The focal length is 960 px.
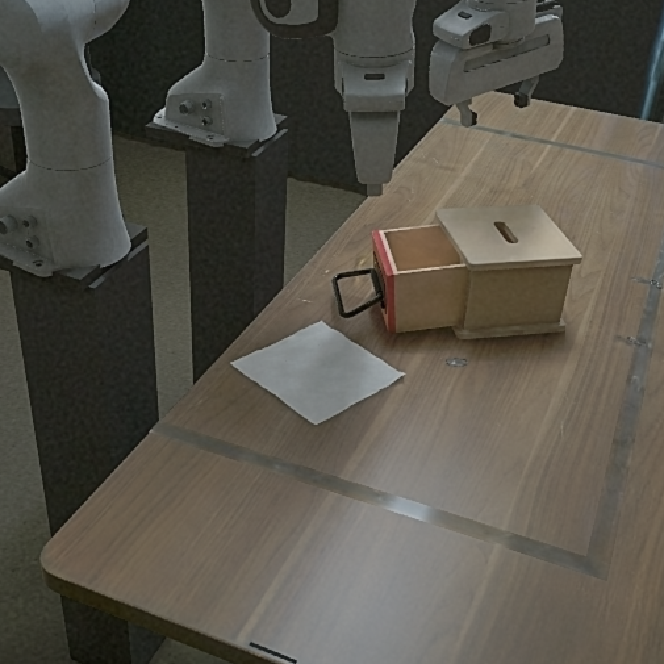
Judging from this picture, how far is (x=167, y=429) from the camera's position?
1.049 meters

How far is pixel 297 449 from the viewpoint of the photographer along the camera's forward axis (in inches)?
40.71

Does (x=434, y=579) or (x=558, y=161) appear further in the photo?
(x=558, y=161)

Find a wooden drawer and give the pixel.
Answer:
[425,279]

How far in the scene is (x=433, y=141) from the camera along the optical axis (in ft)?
5.823

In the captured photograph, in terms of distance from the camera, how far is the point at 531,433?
1.080 m

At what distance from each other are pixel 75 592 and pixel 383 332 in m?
0.531

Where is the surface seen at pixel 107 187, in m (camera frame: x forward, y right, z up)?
(1.278, -0.300, 0.193)

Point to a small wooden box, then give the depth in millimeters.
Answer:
(539, 259), 1188 millimeters

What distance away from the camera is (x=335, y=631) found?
834mm

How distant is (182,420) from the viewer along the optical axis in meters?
1.063

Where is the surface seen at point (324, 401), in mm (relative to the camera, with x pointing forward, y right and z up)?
(1101, -9, -80)

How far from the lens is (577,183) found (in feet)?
5.429

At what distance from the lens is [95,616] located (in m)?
1.695

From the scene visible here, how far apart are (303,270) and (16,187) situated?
0.404 metres

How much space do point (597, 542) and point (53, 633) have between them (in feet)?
4.188

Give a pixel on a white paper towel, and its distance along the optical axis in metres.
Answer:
[329, 372], 1.150 metres

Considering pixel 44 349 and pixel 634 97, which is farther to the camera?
pixel 634 97

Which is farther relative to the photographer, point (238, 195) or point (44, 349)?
point (238, 195)

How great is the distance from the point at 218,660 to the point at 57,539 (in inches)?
40.09
